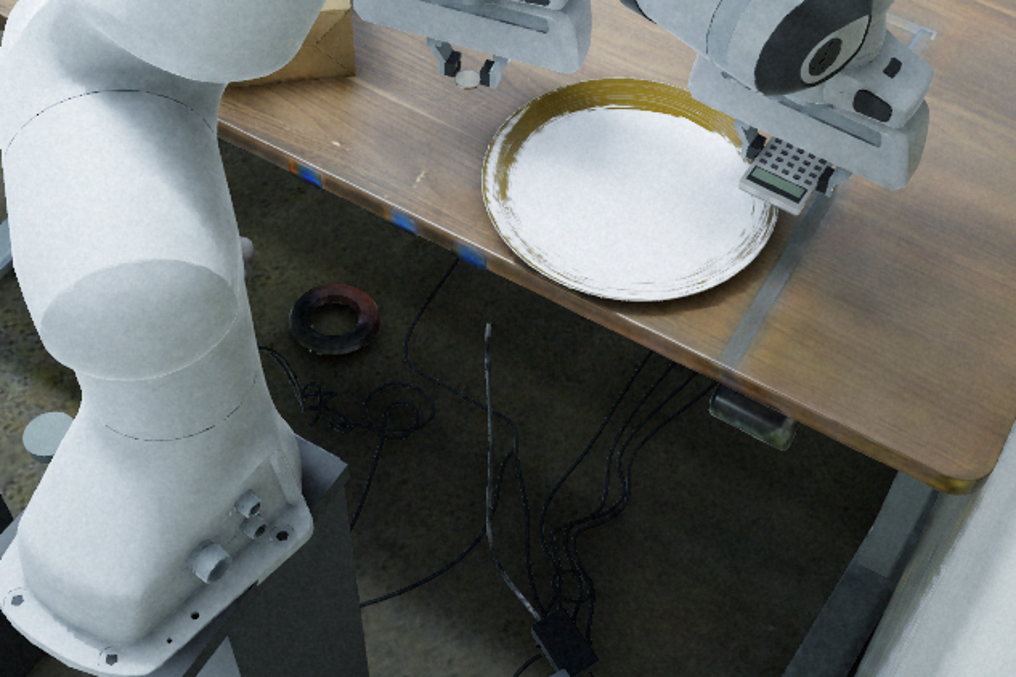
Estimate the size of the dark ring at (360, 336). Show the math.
Actual size ~ 13.9 cm
Edge pixels: (288, 320), (380, 320)
Apparent size = 380 - 288 = 92 px
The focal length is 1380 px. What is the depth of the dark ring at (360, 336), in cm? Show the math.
Distance from the camera = focal length * actual size / apparent size = 1380 * 13.9 / 92 = 208.5 cm
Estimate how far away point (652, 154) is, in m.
1.25
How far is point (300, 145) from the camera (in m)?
1.23
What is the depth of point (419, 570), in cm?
190.6
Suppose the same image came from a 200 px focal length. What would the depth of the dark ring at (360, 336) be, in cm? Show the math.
Distance from the camera = focal length * actual size / apparent size = 200 * 13.9 / 92 = 30.2 cm
